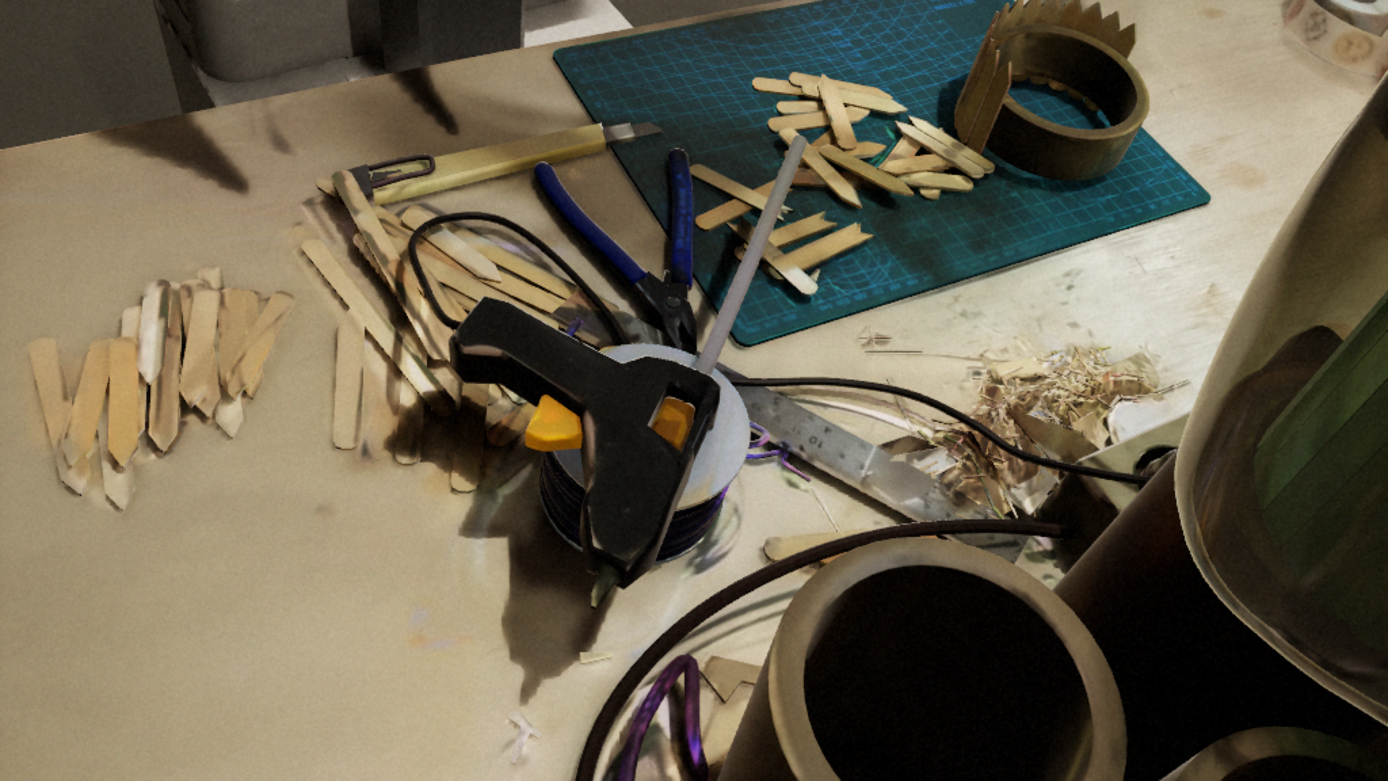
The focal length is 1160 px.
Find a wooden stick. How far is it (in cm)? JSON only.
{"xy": [884, 178], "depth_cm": 60.8}
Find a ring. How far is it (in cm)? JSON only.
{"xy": [1083, 67], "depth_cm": 66.8}
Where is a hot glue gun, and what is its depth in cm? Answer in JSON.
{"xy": [655, 404], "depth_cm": 43.0}
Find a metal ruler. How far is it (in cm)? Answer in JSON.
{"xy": [893, 491], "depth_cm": 49.9}
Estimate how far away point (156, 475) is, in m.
0.461
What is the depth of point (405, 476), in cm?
47.6
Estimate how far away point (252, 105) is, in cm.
59.5
